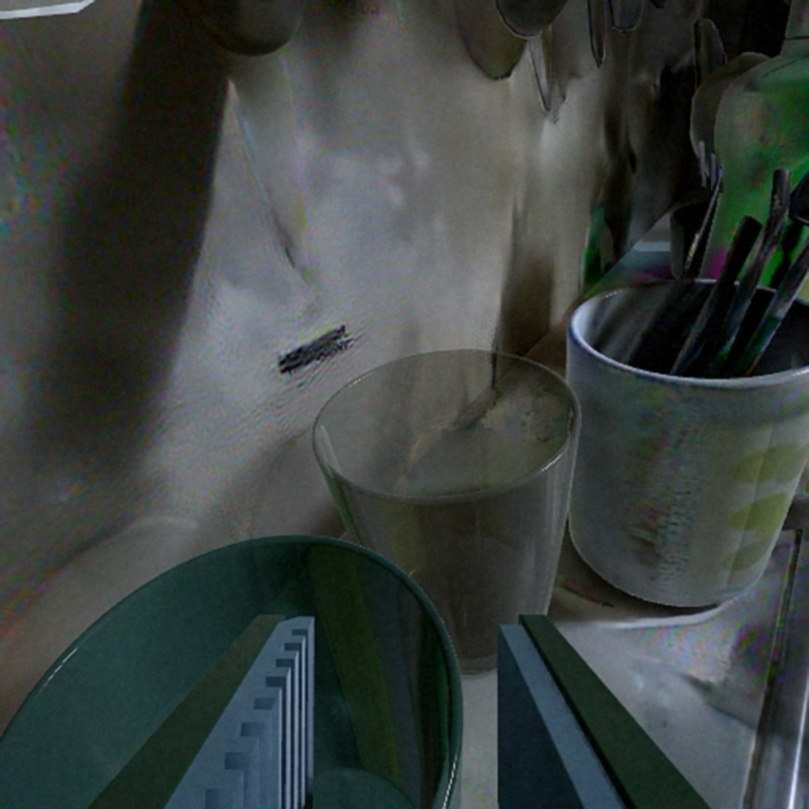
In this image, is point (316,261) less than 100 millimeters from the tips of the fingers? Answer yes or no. no
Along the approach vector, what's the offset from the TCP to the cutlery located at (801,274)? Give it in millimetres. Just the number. 102
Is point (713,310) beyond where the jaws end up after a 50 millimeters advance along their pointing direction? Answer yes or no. yes
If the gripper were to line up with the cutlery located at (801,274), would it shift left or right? right
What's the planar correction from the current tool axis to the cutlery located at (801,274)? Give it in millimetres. right 127 / up 83
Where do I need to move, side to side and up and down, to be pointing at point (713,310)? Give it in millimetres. right 111 / up 76
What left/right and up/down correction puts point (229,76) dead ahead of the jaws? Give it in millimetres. left 54 / up 143
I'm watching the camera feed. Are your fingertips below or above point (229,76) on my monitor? below
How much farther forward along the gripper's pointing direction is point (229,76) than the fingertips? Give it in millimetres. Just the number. 95
